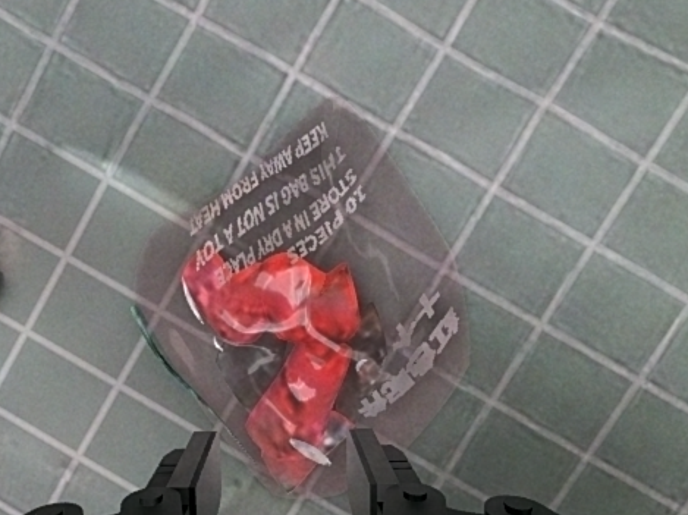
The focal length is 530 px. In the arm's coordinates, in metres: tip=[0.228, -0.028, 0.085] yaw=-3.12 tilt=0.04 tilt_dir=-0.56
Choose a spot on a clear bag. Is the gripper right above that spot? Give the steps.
Clear bag: at (338, 247)
Going straight down, the gripper lands at: (288, 408)
Offset right in the image ≈ 0.020 m
Offset up in the image ≈ 0.062 m
Image right, in the arm's axes = (cos(yaw), sin(yaw)) = (cos(-3.12), sin(-3.12)) = (-1.000, -0.022)
Image up, in the arm's axes = (-sin(yaw), cos(yaw)) = (0.022, -1.000)
Move = offset right × image right + offset up × image up = 0.020 × (-1.000, -0.022) + 0.062 × (0.022, -1.000) = (-0.019, -0.062) m
Target = tip + move = (0.228, -0.028) + (-0.019, -0.062) = (0.209, -0.090) m
Distance to move = √((-0.019)² + (-0.062)²) = 0.065 m
Lined up (within 0.02 m)? 0.065 ≥ 0.02, so no
